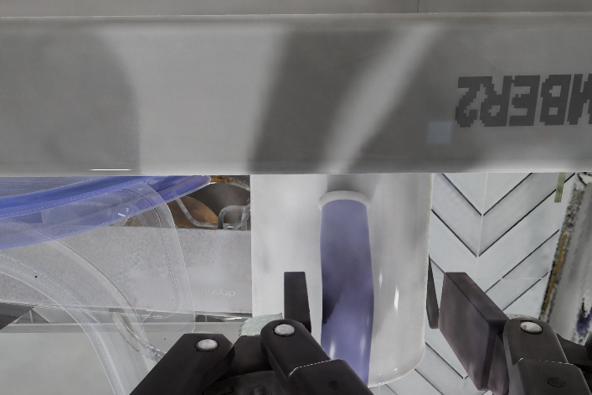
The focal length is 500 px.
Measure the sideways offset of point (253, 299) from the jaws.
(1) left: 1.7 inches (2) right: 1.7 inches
1
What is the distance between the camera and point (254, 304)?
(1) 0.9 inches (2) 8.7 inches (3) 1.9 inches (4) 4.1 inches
2
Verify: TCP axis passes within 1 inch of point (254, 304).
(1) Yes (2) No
2
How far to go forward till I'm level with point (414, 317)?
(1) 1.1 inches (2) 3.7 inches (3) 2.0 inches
1
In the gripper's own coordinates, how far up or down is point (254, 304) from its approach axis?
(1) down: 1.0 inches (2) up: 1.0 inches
1
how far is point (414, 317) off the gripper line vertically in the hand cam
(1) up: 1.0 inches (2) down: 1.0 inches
2
